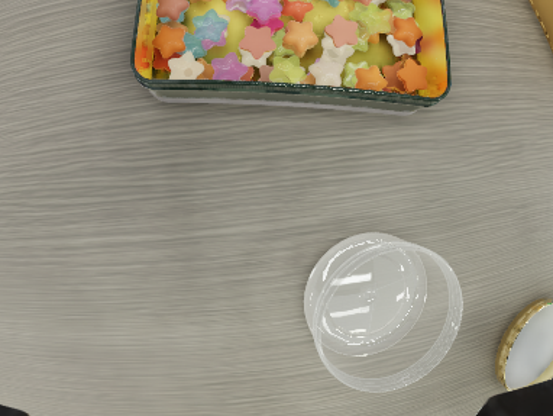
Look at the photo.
How far do you reckon the round jar lid near (542, 344) is from the light orange star candy near (301, 41)? In centimeters, please. Answer in JSON.
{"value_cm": 30.7}
Tell me the distance between the camera and the clear jar near (401, 297). In centimeters, please. Answer in JSON.
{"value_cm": 22.2}
please estimate depth for the blue jelly star near (207, 29)
In centimeters, please. Answer in JSON.
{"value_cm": 18.1}
Need depth of the round jar lid near (542, 344) from the camera. In centimeters, please. Answer in JSON.
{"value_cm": 24.2}
How far back from the lens is the light orange star candy near (301, 41)? In centimeters, please. Answer in JSON.
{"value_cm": 18.6}
Say how far the surface at (5, 238) is from the surface at (249, 277). In centimeters, please. Answer in JSON.
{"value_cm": 17.2}
Camera distance of the surface at (7, 119)? In centimeters, please. Answer in JSON.
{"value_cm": 19.3}
